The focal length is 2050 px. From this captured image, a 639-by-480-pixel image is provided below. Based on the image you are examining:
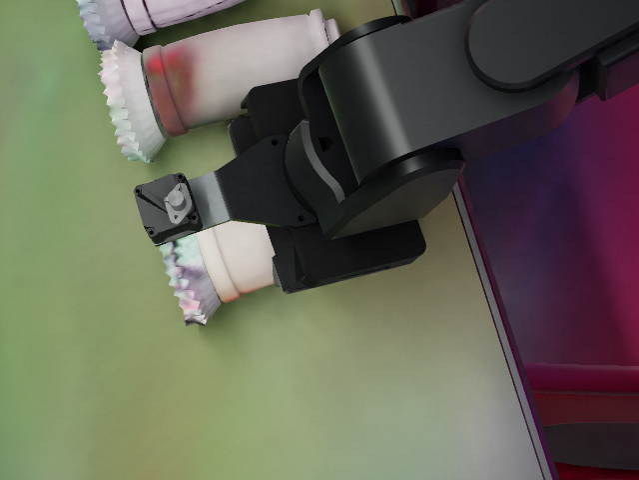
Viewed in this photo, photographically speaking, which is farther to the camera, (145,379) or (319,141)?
(145,379)

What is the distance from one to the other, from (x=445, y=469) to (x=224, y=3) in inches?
10.95

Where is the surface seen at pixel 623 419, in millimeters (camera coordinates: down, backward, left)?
(121, -1381, -205)

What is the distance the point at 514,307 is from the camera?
4.325ft

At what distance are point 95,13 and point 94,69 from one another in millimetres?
63

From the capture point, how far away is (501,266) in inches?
52.13

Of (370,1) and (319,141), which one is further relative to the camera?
(370,1)

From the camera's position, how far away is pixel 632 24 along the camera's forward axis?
88.4 cm

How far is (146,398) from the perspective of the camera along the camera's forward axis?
1.113m

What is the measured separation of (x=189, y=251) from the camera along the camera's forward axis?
106.1cm

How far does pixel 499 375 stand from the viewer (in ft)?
3.520

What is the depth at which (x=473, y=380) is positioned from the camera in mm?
1075

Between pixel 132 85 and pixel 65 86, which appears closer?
pixel 132 85

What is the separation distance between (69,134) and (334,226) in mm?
251

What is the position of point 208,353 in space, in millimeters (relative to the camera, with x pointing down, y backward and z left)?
(61, -1110, 60)

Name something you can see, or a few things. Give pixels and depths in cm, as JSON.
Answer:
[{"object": "serrated ring", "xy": [187, 259], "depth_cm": 105.9}]

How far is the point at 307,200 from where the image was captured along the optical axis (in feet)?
3.170

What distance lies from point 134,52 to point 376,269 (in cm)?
19.0
